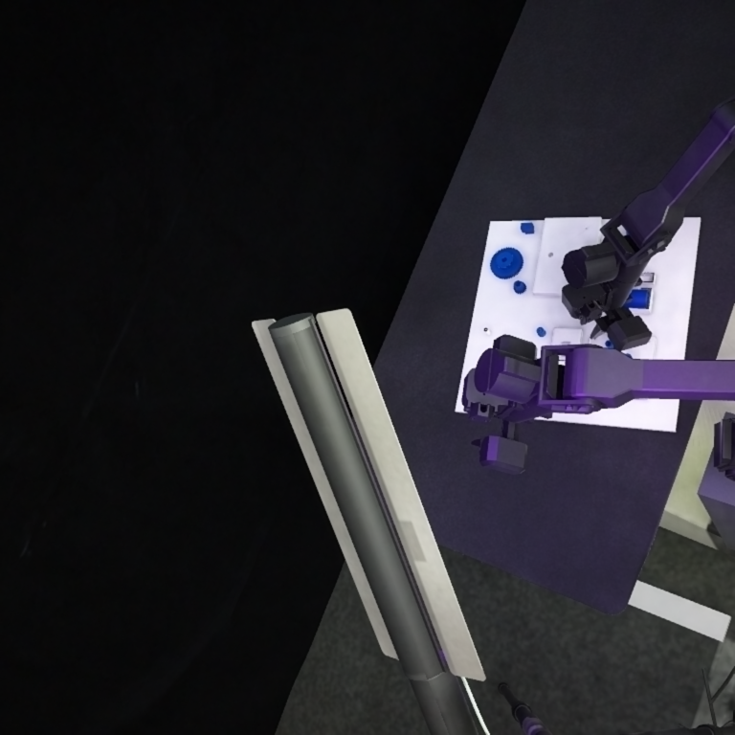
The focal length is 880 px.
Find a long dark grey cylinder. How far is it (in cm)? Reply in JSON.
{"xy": [328, 456], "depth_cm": 76.5}
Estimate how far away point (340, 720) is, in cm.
240.0
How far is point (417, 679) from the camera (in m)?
0.821
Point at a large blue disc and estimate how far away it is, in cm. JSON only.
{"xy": [506, 257], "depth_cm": 163.0}
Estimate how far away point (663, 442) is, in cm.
142.3
